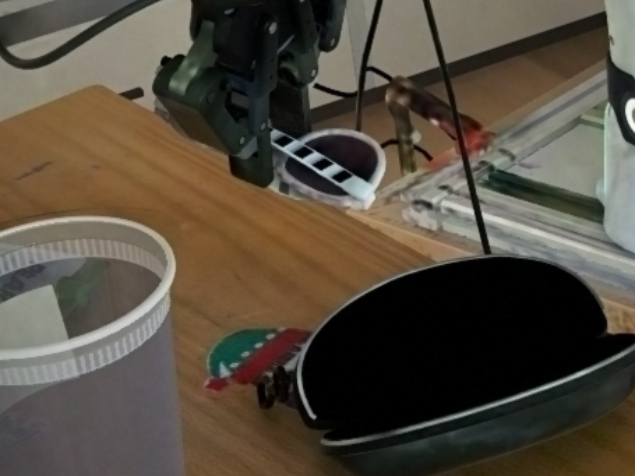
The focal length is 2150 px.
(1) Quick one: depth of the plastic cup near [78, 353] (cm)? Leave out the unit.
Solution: 89.9
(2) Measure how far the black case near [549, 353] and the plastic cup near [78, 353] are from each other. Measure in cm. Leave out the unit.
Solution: 24.7
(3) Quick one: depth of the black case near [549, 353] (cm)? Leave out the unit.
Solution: 102.8
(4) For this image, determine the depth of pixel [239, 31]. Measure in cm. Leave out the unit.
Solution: 96.9
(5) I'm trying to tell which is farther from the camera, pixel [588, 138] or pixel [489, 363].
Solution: pixel [588, 138]
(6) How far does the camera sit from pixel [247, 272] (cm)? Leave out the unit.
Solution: 121.3
